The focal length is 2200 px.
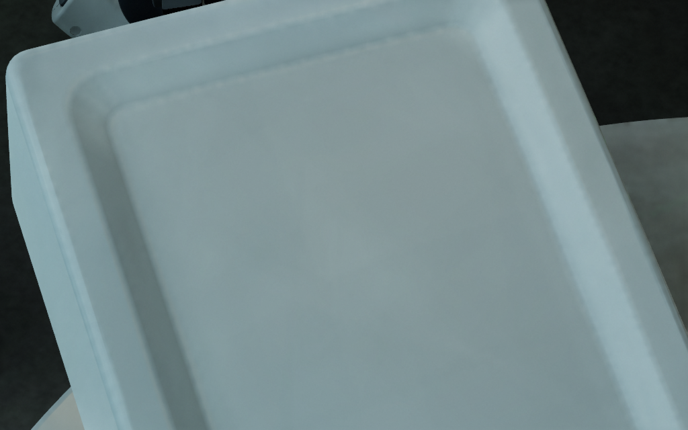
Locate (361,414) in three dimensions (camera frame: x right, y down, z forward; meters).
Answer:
(0.008, 0.091, 1.002)

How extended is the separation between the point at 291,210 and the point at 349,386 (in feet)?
0.30

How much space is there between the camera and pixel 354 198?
1.04 metres

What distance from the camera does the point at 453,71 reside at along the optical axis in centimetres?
107.6

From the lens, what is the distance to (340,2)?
1.07 meters

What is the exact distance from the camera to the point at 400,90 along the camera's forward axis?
1.07 m

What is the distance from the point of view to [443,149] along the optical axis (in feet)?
3.48

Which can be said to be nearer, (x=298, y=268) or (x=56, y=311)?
(x=298, y=268)

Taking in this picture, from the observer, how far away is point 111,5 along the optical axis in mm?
1336

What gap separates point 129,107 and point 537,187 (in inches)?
7.83

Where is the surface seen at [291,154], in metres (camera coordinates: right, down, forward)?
(-0.025, -0.029, 1.050)

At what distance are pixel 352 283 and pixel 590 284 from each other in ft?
0.37

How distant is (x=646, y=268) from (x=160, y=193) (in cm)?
23.1

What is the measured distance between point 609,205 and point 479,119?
3.03 inches

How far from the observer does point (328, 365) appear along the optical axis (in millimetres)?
1010

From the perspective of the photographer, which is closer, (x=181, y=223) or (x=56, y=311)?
(x=181, y=223)

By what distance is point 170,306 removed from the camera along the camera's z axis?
1013 millimetres

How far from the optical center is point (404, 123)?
1.06 meters

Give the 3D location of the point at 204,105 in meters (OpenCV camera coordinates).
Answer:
(-0.067, -0.052, 1.055)

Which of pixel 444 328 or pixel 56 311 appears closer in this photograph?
pixel 444 328

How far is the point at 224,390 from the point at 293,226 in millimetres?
88
